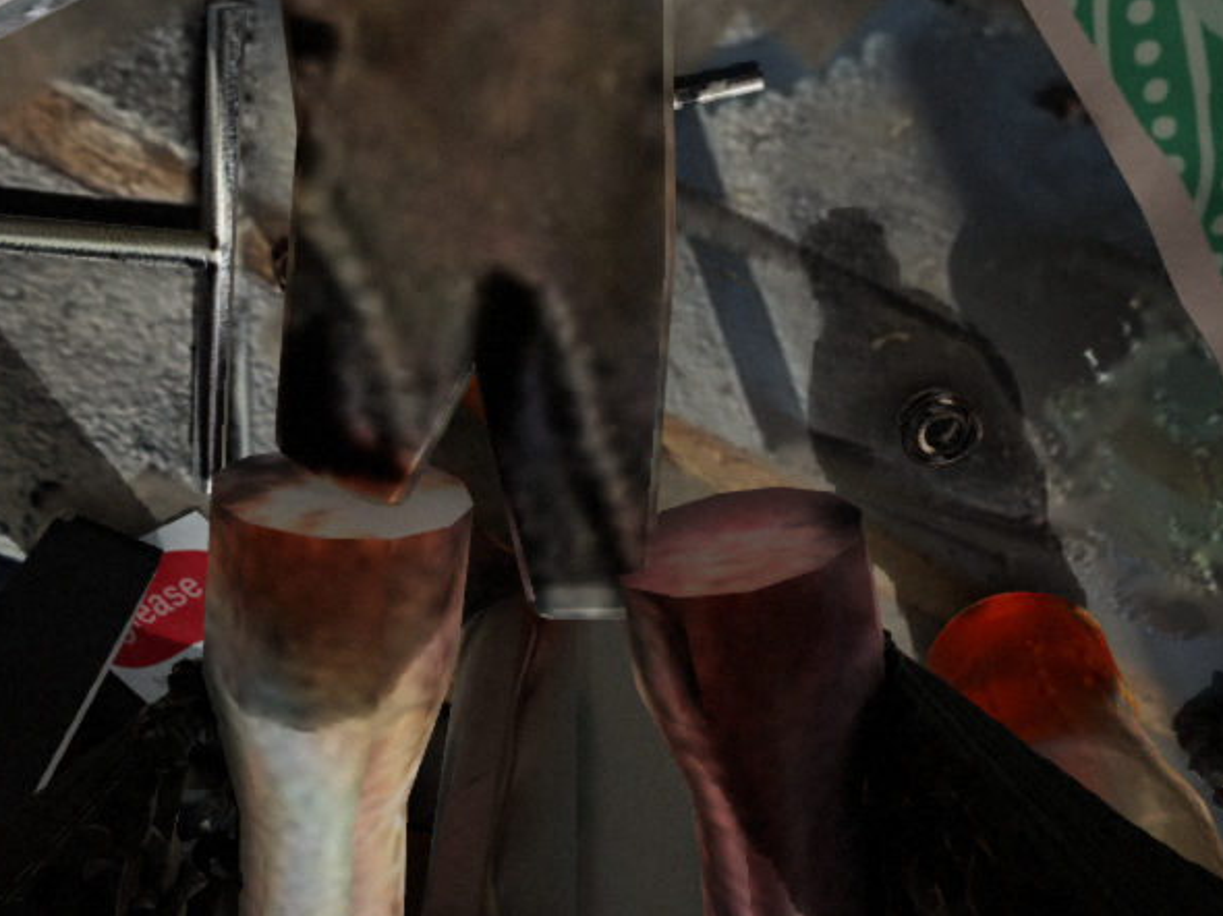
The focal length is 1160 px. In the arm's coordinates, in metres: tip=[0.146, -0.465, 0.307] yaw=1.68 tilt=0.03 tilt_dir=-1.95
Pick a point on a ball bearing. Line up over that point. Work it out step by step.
Ball bearing: pixel (960, 440)
Spot straight below the gripper: (580, 30)
Error right in the image ≈ 0.135 m
Error up in the image ≈ -0.148 m
Image right, in the arm's axes = (cos(yaw), sin(yaw)) = (cos(1.68), sin(1.68)) = (-0.109, 0.994)
Image up, in the arm's axes = (-sin(yaw), cos(yaw)) = (-0.994, -0.109)
Move = error right × image right + error up × image up = 0.135 × (-0.109, 0.994) + (-0.148) × (-0.994, -0.109) = (0.132, 0.150) m
New position = tip + move = (0.146, -0.465) + (0.132, 0.150) = (0.278, -0.315) m
Distance to move = √(0.132² + 0.150²) = 0.200 m
Already lined up (within 0.02 m)? 0.200 ≥ 0.02, so no
